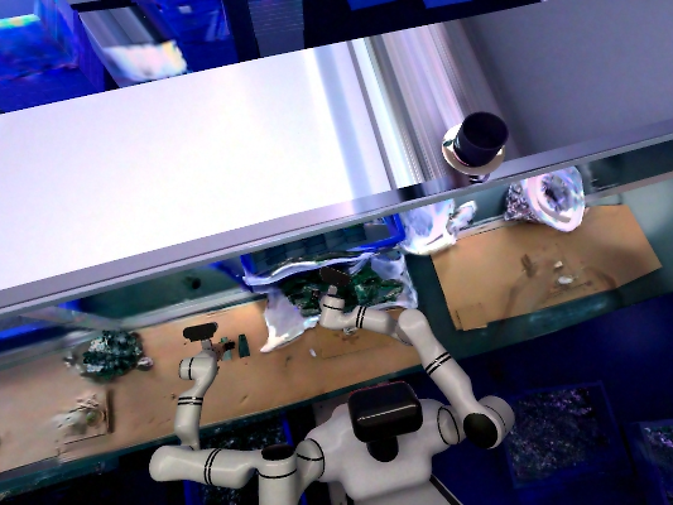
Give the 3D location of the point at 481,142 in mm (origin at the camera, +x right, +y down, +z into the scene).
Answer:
(380, -289, 919)

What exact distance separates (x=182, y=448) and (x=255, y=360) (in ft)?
1.528

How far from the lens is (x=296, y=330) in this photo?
4.110ft

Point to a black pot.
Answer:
(469, 148)

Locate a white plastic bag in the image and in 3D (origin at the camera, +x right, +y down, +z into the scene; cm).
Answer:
(273, 278), at (-21.8, 9.0, 118.7)

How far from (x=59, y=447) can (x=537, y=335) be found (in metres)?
1.686

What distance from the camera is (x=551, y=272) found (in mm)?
1349

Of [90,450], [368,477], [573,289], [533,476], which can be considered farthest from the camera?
[533,476]

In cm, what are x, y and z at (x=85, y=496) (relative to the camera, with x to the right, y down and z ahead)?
(-90.3, 87.7, 122.9)

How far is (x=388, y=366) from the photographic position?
123.2 centimetres

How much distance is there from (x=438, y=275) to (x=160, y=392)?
1079 millimetres

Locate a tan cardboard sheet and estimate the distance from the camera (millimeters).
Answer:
[52,394], 1174 millimeters

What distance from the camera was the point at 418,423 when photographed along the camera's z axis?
70.3 cm

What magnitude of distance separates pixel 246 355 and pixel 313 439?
515 mm

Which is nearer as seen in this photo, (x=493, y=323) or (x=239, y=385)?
(x=239, y=385)

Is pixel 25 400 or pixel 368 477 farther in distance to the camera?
pixel 25 400

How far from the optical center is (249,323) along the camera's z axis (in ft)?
4.153

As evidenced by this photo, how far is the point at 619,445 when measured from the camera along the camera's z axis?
176.2 centimetres

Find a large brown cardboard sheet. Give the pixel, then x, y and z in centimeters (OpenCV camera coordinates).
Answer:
[528, 273], at (73.4, 8.1, 134.5)

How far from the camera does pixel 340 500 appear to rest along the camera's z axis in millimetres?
1521

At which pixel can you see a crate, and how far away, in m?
[557,447], 1.844 m

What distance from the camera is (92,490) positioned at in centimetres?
125.8
